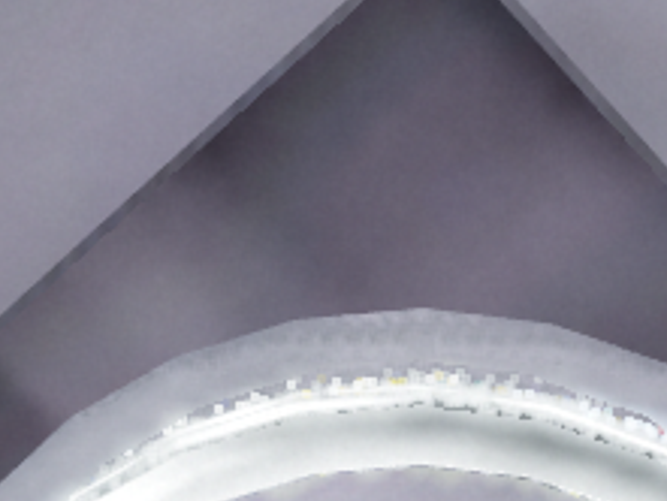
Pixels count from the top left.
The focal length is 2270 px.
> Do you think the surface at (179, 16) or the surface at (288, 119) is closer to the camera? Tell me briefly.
The surface at (179, 16), it seems.
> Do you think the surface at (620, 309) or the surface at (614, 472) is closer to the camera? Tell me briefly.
The surface at (614, 472), it seems.
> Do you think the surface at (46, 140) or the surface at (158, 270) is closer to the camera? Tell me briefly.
The surface at (46, 140), it seems.
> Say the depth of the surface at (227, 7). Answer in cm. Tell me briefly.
The camera is 11.8 cm from the surface at (227, 7).
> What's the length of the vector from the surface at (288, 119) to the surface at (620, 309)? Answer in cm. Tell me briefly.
Straight line: 2.6 cm.
